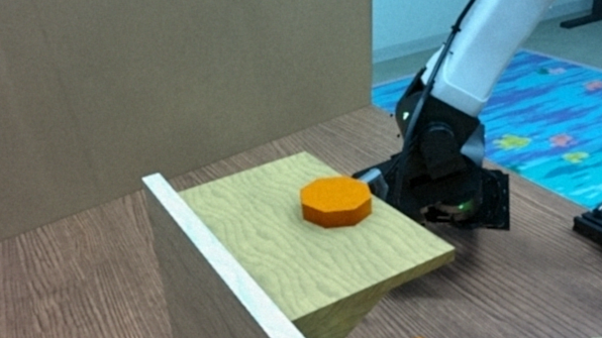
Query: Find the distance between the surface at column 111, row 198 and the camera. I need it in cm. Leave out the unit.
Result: 97.9
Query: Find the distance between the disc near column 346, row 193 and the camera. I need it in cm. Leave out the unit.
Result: 38.4
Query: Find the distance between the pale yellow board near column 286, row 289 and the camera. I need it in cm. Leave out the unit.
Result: 32.4
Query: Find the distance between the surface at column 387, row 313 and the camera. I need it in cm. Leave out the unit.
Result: 70.9
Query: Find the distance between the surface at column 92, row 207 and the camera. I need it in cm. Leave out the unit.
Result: 96.4
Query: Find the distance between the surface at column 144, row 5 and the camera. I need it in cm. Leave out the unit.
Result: 89.4
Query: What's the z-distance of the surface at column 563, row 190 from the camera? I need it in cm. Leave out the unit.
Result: 234.3
